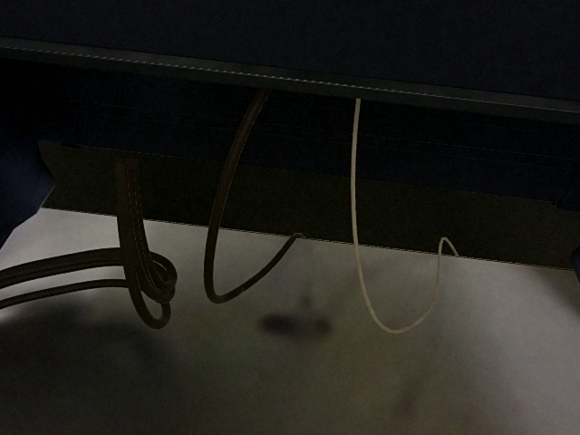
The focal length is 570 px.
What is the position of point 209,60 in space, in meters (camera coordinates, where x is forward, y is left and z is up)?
(0.181, 0.026, 0.050)

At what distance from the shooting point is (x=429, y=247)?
50.92 inches

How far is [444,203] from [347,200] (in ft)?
0.79

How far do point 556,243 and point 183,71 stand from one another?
133.1 cm

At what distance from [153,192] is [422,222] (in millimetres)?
650

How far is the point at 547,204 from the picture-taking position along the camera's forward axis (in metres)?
1.43

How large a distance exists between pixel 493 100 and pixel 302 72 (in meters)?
0.06

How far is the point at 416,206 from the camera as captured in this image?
1390 millimetres

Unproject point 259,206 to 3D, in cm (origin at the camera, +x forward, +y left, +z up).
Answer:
(135.5, 7.3, 2.7)

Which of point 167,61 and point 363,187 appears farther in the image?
point 363,187

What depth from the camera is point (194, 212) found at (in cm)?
132.6

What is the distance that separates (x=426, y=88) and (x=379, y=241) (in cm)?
113.5

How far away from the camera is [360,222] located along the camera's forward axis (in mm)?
1337

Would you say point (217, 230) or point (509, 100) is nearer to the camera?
point (509, 100)

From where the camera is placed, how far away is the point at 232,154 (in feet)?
0.68

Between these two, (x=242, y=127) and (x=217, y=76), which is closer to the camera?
(x=217, y=76)

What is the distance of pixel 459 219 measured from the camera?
136.6 cm

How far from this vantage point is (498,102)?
0.573ft

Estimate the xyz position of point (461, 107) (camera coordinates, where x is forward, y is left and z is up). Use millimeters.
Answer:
(177, -54, 34)

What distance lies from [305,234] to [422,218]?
0.954 ft

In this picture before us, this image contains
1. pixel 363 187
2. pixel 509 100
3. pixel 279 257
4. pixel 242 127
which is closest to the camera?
pixel 509 100

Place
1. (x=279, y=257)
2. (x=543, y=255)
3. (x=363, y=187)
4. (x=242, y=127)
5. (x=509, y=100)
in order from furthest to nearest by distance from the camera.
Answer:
(x=363, y=187) > (x=543, y=255) > (x=279, y=257) > (x=242, y=127) > (x=509, y=100)

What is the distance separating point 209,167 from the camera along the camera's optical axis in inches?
56.90
